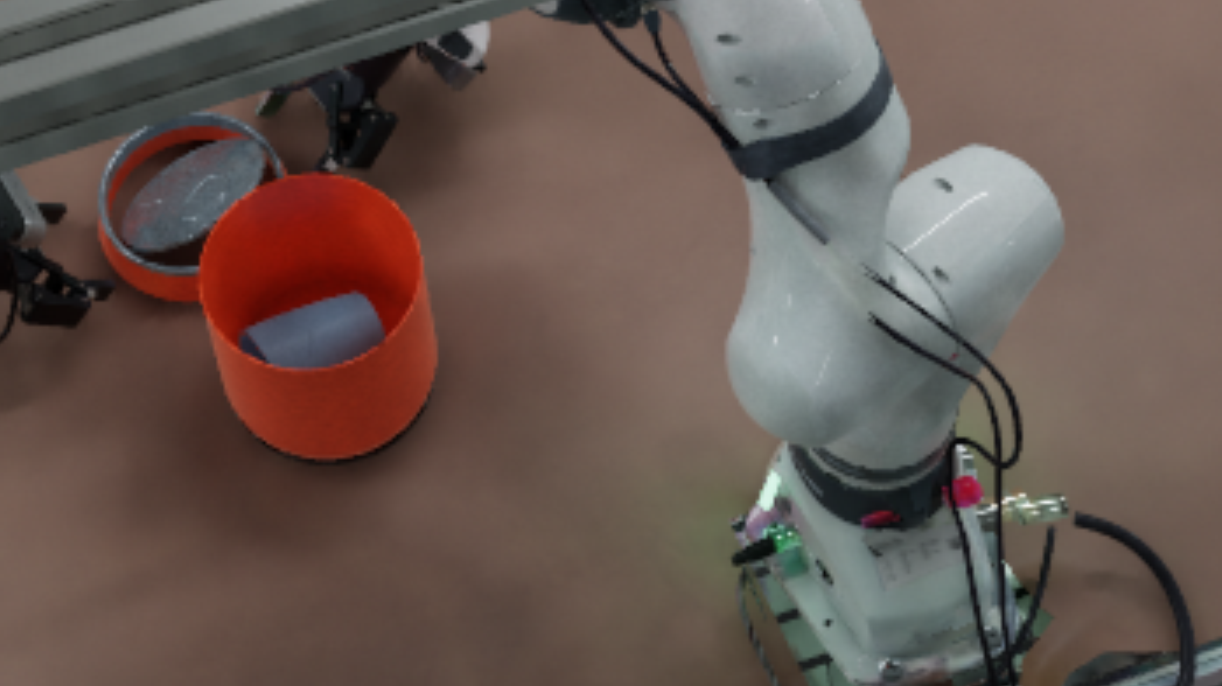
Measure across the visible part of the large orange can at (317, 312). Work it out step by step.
True size ≈ 23.9 cm
Opposite edges: (290, 175), (347, 461)
Size in the image = √((347 − 290)² + (461 − 175)²) = 292 px
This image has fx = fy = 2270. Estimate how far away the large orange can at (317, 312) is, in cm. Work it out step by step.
Distance from the camera = focal length × true size / size in the image = 2270 × 23.9 / 292 = 185.8 cm
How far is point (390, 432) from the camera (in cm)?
185.9
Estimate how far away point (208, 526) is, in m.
1.863
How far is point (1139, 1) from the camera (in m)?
2.052
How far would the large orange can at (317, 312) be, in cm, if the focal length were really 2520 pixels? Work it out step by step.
Distance from the camera = focal length × true size / size in the image = 2520 × 23.9 / 292 = 206.3 cm
